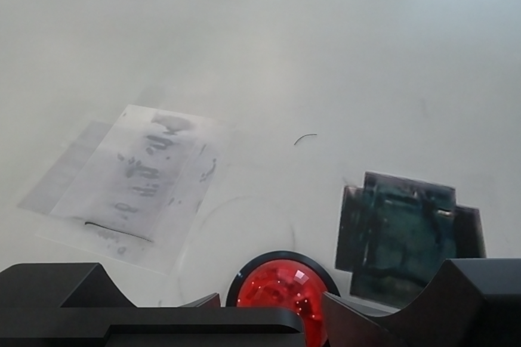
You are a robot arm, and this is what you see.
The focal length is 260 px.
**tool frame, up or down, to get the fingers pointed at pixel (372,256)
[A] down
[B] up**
A

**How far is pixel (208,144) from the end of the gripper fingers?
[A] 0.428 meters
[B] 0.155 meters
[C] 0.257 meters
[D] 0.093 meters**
C

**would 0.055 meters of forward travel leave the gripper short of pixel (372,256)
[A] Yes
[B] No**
A

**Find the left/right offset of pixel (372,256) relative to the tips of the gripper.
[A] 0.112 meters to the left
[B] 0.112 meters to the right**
B

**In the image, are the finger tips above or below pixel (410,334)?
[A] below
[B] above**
B

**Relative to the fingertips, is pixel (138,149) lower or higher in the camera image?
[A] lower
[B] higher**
B

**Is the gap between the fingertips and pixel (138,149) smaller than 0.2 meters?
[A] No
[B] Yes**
A

